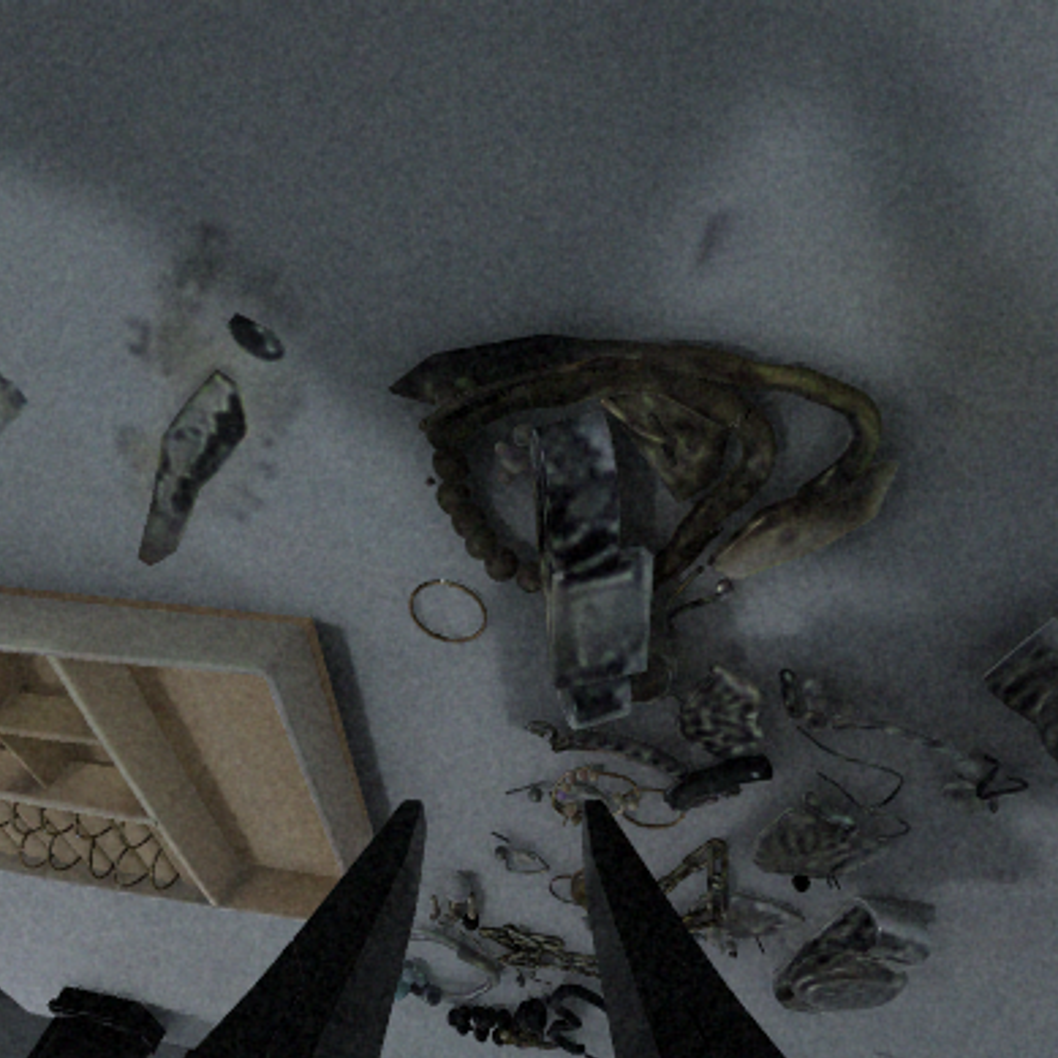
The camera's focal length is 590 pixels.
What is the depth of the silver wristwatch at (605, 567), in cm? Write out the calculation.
Real span: about 2.5 cm
Opposite edges: (539, 574), (652, 563)
Span in the image = sqrt((652 - 539)^2 + (574 - 563)^2) = 114 px
Distance from the camera = focal length * real span / span in the image = 590 * 2.5 / 114 = 12.9 cm
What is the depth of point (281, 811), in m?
0.237
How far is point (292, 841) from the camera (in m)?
0.250
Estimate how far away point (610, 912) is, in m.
0.092
